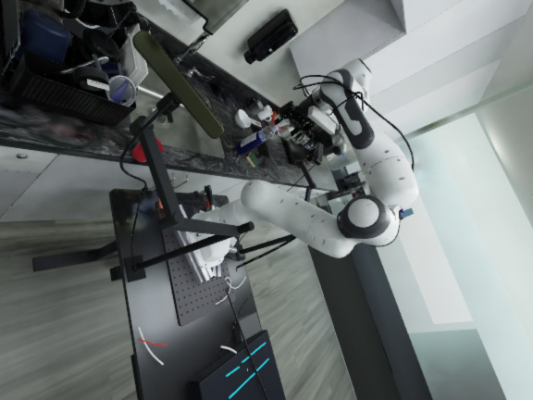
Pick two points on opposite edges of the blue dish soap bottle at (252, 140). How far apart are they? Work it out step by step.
Actual size ≈ 24.0 cm
Edge pixels: (236, 151), (271, 129)
Apparent size = √((271 - 236)² + (151 - 129)²) = 41 px
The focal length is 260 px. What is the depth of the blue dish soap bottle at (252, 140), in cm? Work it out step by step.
Depth = focal length × actual size / apparent size = 260 × 24.0 / 41 = 152.2 cm
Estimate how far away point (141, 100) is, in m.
1.226
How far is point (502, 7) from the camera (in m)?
1.123
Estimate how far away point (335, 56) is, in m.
1.282
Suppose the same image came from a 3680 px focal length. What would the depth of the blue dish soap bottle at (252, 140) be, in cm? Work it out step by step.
Depth = focal length × actual size / apparent size = 3680 × 24.0 / 41 = 2154.1 cm
